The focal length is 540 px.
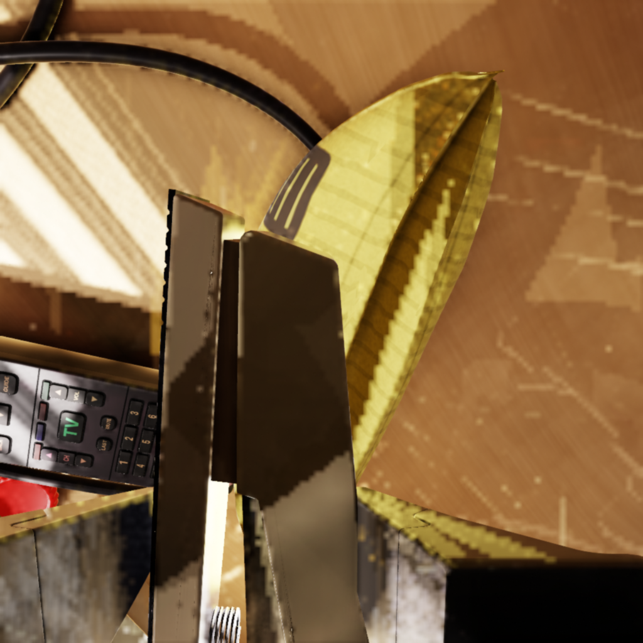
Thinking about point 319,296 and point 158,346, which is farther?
point 158,346

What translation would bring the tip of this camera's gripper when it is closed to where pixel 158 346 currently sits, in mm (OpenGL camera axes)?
(-59, 33, -109)

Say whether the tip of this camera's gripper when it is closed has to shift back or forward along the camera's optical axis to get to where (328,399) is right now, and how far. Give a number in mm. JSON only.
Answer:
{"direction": "back", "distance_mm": 27}

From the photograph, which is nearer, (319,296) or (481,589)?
(481,589)

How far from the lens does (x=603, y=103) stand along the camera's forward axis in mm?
218

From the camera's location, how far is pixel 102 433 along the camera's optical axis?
23.1 cm

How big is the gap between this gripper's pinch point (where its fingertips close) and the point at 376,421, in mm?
77

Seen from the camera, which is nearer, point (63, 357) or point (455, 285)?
point (63, 357)

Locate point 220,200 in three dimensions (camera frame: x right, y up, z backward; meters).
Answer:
(-0.041, 0.049, -0.219)

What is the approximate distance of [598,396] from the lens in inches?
11.11

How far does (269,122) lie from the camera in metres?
0.21

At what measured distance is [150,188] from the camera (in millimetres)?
214

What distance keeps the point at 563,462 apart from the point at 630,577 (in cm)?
26.2

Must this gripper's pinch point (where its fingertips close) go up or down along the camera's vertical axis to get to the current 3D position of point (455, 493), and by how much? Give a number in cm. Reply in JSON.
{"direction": "down", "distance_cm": 5.1}

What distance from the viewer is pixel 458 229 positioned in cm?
17.7

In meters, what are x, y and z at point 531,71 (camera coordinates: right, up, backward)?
(0.081, 0.096, -0.210)

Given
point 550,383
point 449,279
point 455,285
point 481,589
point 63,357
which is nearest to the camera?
point 481,589

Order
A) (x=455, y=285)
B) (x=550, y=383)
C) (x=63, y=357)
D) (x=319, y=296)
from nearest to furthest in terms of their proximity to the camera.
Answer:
(x=319, y=296) < (x=63, y=357) < (x=455, y=285) < (x=550, y=383)

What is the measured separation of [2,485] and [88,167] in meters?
0.16

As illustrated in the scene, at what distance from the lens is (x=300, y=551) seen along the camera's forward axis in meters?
0.11

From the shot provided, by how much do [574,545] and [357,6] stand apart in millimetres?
317

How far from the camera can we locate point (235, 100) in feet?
0.67

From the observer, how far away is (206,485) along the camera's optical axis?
11.0 centimetres

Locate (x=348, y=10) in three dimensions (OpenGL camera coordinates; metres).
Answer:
(0.010, 0.111, -0.194)

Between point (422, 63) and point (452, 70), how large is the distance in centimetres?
1.2
